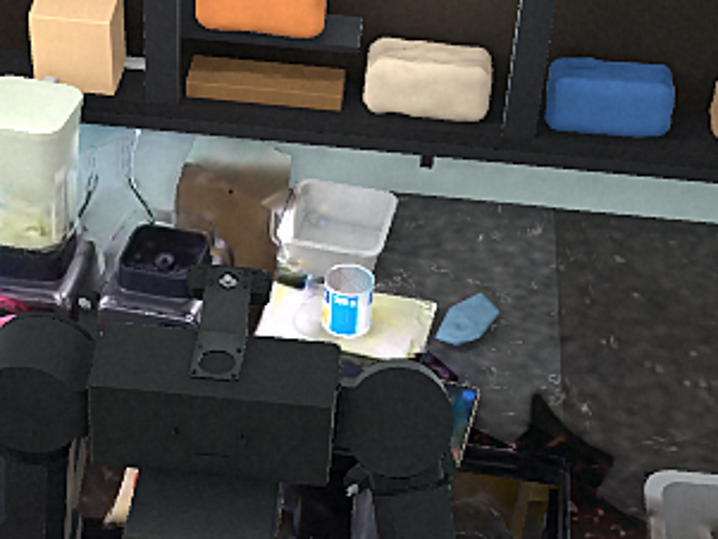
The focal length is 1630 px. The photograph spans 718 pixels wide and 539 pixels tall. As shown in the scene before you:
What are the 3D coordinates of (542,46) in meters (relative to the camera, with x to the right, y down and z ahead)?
(0.270, -0.327, 2.400)

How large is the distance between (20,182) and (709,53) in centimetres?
106.4

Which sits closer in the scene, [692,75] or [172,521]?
[172,521]

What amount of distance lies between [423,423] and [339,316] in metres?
0.63

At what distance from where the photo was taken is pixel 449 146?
251.5 centimetres

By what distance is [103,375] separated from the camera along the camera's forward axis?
68.00 inches

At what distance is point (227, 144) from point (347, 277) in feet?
1.37

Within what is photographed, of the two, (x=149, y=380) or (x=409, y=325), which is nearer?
(x=149, y=380)

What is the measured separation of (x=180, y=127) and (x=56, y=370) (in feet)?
2.81

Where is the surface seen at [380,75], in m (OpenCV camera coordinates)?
(0.033, -0.294, 2.473)

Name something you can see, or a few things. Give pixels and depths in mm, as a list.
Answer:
- blender jug (44, 215): 2440 mm
- flat brown carton (277, 87): 2512 mm
- rectangular container (335, 227): 2616 mm

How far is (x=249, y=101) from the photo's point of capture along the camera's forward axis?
8.266ft

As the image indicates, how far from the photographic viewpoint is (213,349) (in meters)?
1.77

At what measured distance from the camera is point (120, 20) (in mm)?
2511

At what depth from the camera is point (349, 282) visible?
2364 millimetres

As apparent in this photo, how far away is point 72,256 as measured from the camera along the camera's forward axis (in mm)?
2540

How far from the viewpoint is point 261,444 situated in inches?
68.85
